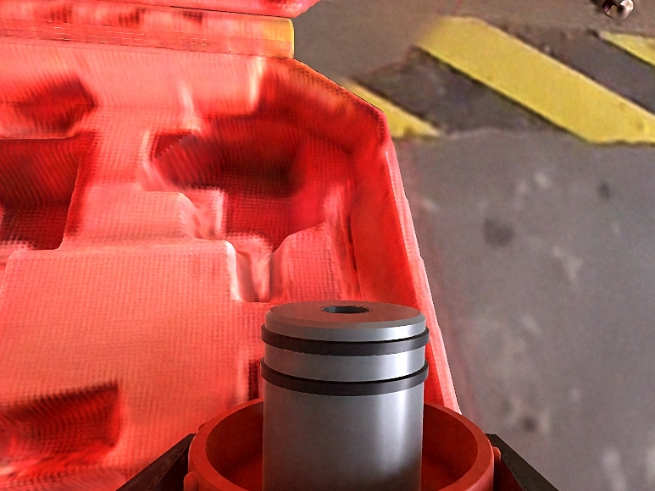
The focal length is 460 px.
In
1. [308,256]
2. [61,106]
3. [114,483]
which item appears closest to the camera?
[114,483]

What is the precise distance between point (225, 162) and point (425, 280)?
98 millimetres

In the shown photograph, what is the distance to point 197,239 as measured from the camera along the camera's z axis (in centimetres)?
15.2

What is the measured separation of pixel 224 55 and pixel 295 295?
9.0 cm

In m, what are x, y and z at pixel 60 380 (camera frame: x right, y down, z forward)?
(-0.066, 0.034, 0.119)

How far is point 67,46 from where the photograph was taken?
0.515ft

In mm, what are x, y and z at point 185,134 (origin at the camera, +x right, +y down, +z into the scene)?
(-51, -40, 172)

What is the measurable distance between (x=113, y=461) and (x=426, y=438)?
76 millimetres

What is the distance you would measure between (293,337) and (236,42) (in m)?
0.124

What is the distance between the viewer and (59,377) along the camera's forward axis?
120mm

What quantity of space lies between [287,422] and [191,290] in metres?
0.063

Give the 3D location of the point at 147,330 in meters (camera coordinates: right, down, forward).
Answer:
(-0.048, 0.023, 0.128)

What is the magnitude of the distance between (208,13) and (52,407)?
13.3cm

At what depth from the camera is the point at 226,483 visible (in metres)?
0.076

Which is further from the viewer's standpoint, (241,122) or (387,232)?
(241,122)

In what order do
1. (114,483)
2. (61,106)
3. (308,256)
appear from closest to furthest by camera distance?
1. (114,483)
2. (308,256)
3. (61,106)

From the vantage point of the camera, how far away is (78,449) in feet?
0.394

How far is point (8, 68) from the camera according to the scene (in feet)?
0.519

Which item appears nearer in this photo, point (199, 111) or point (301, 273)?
point (301, 273)

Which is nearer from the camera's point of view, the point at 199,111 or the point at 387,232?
the point at 387,232

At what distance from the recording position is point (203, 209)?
7.08 inches

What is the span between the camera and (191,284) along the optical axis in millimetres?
136

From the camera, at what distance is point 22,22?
6.07 inches
